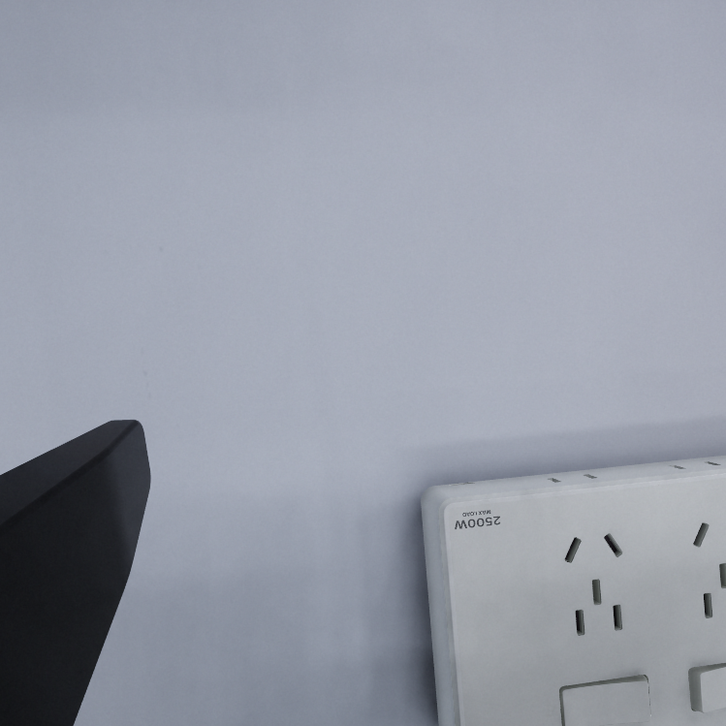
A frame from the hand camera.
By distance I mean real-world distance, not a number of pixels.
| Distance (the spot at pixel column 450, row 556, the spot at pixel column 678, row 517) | 76 mm |
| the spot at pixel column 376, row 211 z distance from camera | 275 mm |
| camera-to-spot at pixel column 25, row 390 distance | 258 mm |
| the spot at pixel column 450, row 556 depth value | 252 mm |
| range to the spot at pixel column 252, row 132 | 269 mm |
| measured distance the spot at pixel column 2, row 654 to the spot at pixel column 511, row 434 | 221 mm |
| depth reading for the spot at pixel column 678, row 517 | 263 mm |
